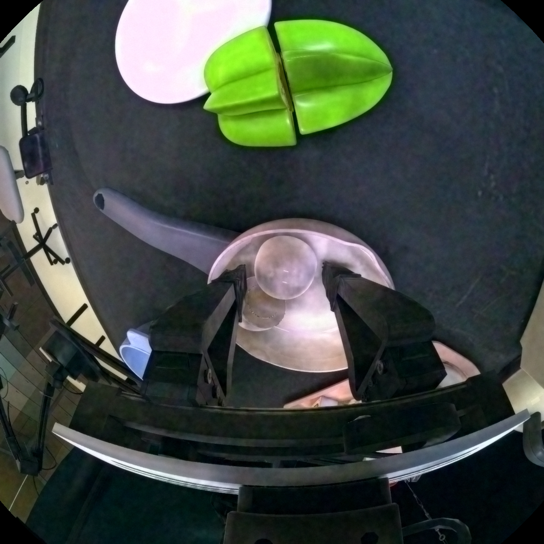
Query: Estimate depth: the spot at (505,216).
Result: approximately 9.5 cm
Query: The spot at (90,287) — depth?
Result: approximately 27.1 cm
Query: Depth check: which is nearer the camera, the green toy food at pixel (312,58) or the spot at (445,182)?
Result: the green toy food at pixel (312,58)
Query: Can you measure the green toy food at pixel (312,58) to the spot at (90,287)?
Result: approximately 35.0 cm
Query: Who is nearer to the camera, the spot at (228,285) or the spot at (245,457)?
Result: the spot at (245,457)
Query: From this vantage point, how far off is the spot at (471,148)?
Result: approximately 8.5 cm
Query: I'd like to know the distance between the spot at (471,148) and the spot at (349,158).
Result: approximately 6.8 cm
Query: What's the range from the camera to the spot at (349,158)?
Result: approximately 11.1 cm
